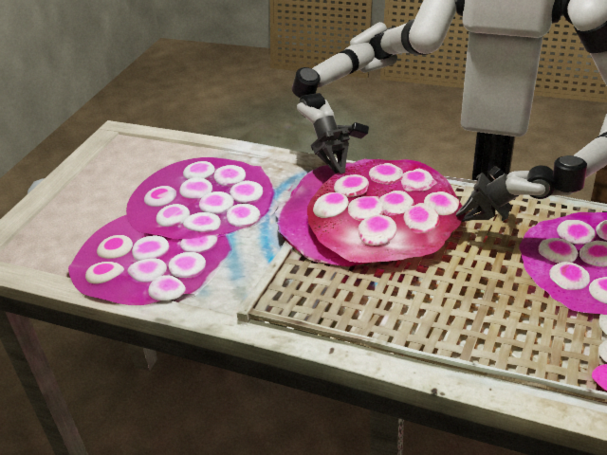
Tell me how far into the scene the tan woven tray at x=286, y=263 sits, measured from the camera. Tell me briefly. 1.60 m.
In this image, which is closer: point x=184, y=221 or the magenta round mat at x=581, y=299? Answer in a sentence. The magenta round mat at x=581, y=299 is nearer.
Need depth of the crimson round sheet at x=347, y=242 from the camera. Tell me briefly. Somewhere near 1.59 m.
